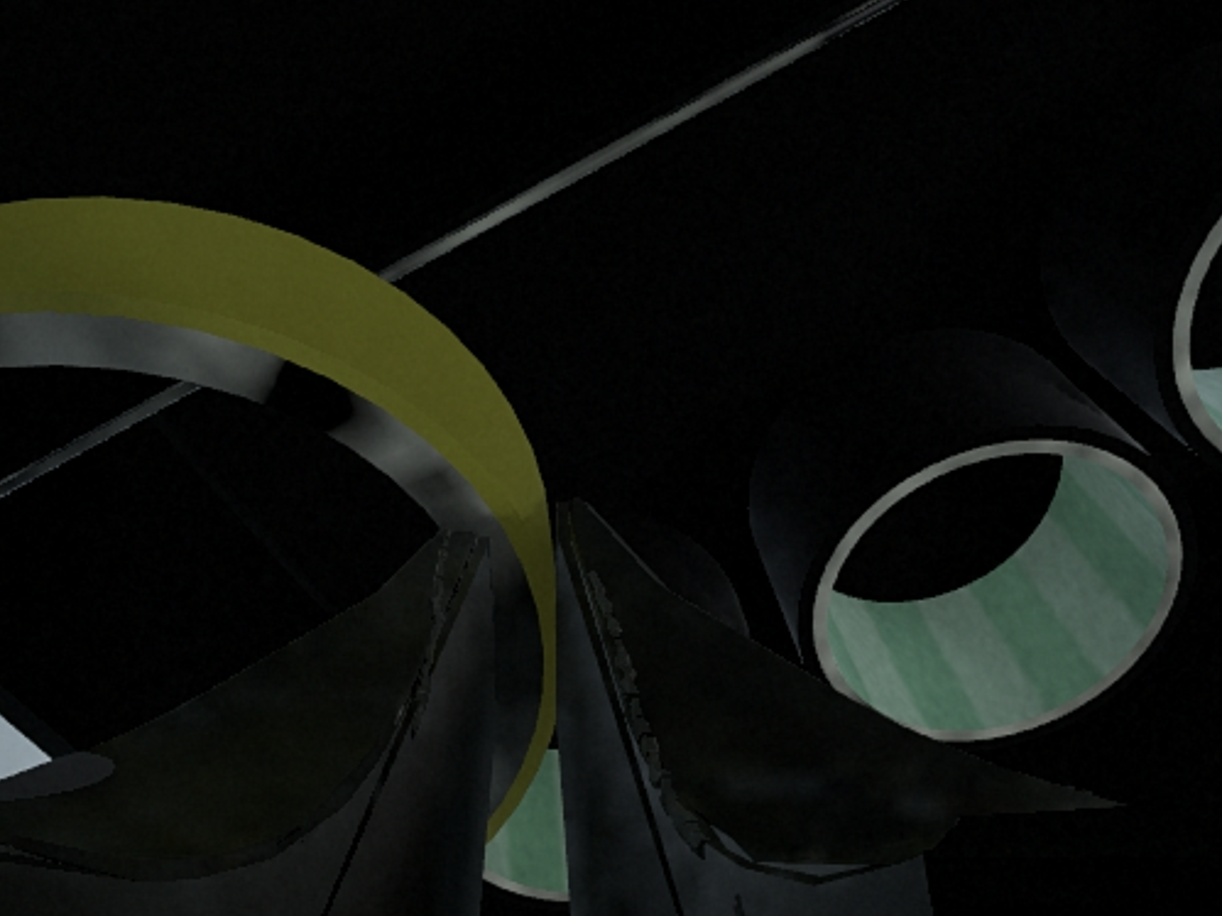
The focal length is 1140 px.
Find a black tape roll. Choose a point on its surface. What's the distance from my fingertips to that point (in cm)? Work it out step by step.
Where the fingertips would meet: pixel (523, 487), depth ≈ 11.5 cm
Black tape roll: pixel (1012, 662), depth ≈ 27.8 cm
Forward = object depth - fingertip depth = 27.8 - 11.5 = 16.3 cm
Right of the fingertips ≈ 11.6 cm
Down from the fingertips ≈ 5.9 cm
Distance = √(forward² + right² + down²) = √(16.3² + 11.6² + 5.9²) = 20.9 cm
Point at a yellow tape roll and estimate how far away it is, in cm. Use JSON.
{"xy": [86, 307], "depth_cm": 8.6}
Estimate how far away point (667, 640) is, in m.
0.067
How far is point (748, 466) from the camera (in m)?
0.286
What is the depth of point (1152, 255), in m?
0.221
